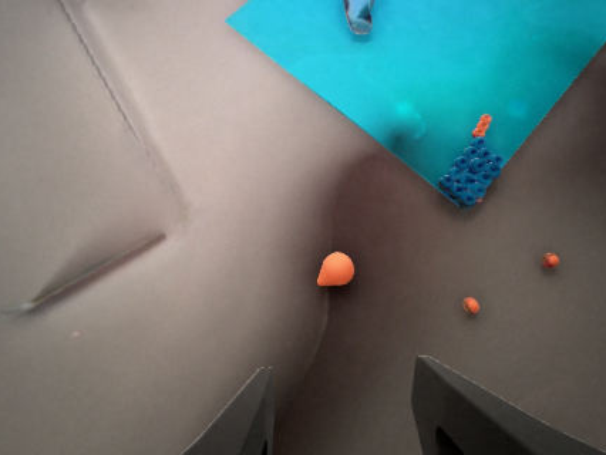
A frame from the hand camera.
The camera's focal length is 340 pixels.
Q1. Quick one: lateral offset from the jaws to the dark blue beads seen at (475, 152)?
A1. right 6.6 centimeters

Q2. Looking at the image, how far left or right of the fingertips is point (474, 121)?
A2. right 7.0 centimeters

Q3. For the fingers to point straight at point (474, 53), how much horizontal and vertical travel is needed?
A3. right 7.4 centimeters, up 9.2 centimeters

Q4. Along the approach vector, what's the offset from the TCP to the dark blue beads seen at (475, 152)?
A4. around 8.6 centimeters

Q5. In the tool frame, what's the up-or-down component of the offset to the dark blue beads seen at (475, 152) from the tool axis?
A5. up 4.7 centimeters

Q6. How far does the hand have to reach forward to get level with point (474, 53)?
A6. around 11.9 centimeters

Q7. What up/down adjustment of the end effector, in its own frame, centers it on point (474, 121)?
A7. up 6.0 centimeters

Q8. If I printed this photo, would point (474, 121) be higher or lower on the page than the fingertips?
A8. higher

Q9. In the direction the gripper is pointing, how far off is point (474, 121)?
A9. around 9.9 centimeters

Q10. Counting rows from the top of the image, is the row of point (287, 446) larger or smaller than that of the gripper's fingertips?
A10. larger

